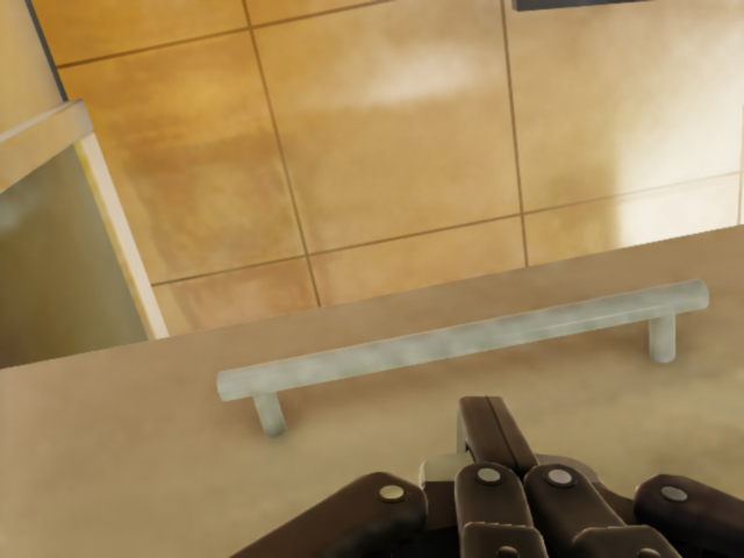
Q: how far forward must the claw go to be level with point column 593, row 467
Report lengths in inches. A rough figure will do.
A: 2 inches
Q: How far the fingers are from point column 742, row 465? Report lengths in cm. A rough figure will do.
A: 11 centimetres
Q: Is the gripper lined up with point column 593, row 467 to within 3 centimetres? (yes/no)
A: no
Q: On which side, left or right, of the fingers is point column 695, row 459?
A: right
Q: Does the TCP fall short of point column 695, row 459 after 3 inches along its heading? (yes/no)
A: no
